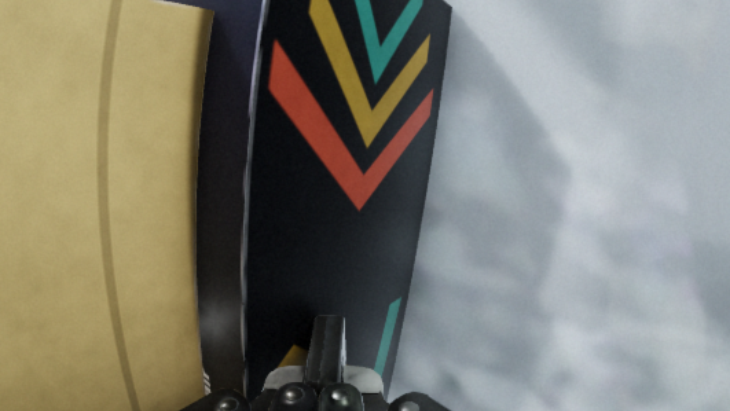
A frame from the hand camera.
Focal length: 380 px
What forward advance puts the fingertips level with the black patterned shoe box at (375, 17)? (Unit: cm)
Something like 2.3 cm.
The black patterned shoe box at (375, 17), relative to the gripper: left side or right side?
I'm going with right.
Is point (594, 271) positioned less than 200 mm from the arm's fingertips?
yes
